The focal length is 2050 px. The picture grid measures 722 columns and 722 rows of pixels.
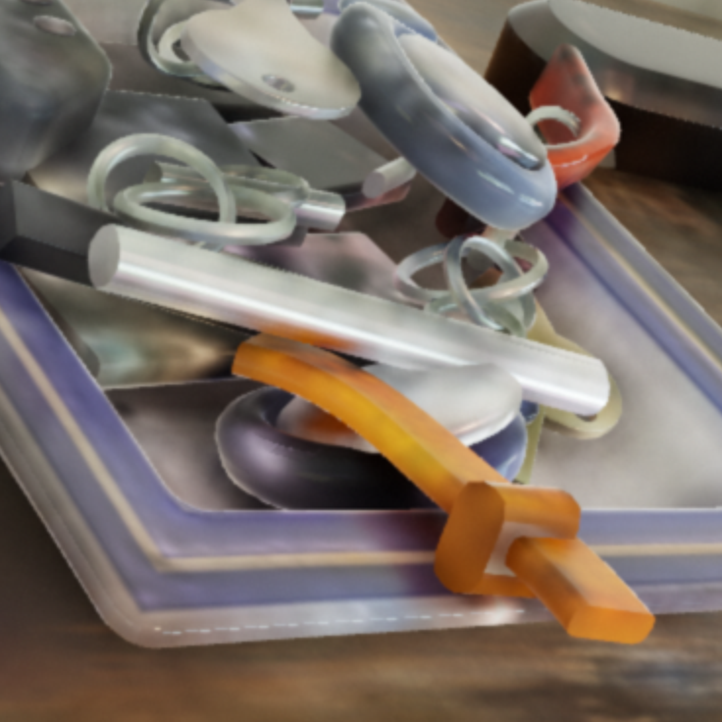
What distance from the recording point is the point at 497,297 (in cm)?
28.8

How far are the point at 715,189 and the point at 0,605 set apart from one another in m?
0.25

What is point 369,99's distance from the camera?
275mm

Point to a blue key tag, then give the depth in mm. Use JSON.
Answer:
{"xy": [377, 40], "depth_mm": 278}

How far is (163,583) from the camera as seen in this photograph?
0.20m

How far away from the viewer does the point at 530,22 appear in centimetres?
42.1

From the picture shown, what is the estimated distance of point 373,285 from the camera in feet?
0.98

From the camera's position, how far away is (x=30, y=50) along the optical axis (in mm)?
282

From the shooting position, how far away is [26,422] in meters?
0.22

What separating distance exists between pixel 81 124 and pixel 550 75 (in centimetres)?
10.7

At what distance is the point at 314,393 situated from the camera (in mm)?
246

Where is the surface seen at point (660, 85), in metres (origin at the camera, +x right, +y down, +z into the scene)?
(0.061, -0.056, 0.421)

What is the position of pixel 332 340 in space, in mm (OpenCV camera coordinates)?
(-3, -2, 249)

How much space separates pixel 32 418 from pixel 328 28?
161 millimetres
